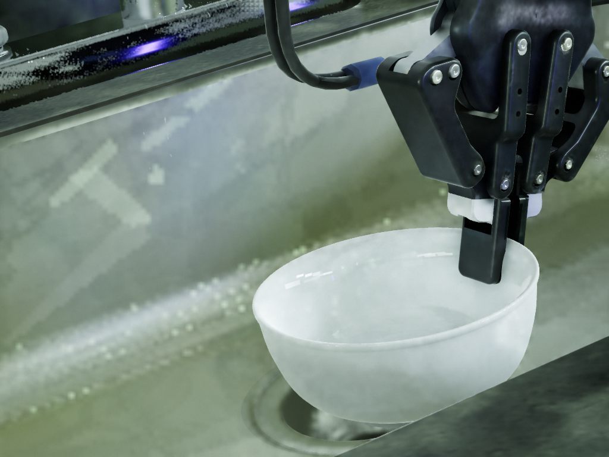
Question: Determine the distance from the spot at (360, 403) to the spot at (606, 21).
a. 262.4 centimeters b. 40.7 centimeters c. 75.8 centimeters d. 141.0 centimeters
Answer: b

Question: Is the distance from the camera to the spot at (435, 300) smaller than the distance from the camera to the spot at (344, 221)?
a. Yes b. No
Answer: a

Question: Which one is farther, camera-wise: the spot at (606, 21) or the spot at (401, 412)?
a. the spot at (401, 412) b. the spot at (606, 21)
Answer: b

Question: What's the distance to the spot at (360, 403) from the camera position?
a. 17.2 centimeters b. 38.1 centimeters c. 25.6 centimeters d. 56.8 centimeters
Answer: d

